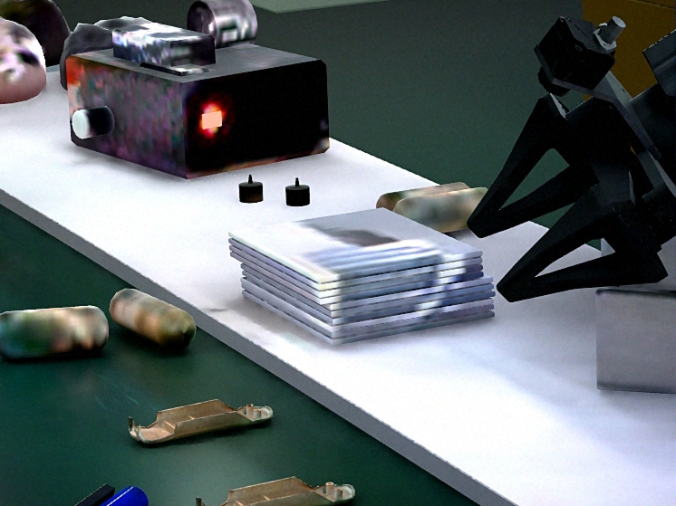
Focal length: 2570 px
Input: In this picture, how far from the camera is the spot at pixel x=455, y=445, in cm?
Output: Somewhere near 152 centimetres.
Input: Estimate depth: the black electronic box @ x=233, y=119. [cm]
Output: It's 222 centimetres away.
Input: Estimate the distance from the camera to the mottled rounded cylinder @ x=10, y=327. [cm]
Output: 175 centimetres, roughly.
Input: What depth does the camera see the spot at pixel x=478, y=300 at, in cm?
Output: It's 176 centimetres away.
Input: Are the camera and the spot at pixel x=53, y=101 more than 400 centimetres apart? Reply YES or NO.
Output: NO
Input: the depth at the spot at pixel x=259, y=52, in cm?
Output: Its depth is about 231 centimetres.
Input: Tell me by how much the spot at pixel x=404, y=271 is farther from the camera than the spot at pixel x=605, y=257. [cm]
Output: Just about 47 centimetres.
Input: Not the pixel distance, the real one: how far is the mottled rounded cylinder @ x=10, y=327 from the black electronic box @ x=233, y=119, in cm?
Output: It's about 52 centimetres.
